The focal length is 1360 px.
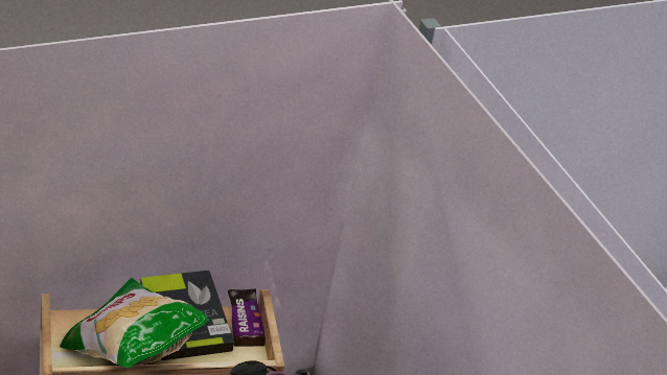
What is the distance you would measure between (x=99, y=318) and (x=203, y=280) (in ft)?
0.827

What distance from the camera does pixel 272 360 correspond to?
7.665ft

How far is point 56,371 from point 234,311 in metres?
0.361

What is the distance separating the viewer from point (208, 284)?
8.192 ft

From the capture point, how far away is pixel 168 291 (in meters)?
2.468

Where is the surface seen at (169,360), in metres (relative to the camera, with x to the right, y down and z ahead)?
(-0.282, 0.300, 2.375)

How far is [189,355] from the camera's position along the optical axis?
2384 mm

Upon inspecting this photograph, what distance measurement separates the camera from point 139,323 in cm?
227.8

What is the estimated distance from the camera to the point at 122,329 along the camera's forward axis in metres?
2.266

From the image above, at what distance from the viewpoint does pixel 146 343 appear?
225.4cm

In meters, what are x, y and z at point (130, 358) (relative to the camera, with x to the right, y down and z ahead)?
(-0.329, 0.278, 2.229)

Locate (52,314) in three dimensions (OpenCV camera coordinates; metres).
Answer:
(-0.491, 0.224, 2.419)

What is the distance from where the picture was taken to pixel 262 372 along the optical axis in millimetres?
2114

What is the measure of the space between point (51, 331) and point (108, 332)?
0.162 meters

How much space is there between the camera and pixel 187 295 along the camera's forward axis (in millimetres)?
2468

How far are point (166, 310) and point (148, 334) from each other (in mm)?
55

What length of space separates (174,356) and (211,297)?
149mm

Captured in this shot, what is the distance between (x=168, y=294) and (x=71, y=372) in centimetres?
27.2
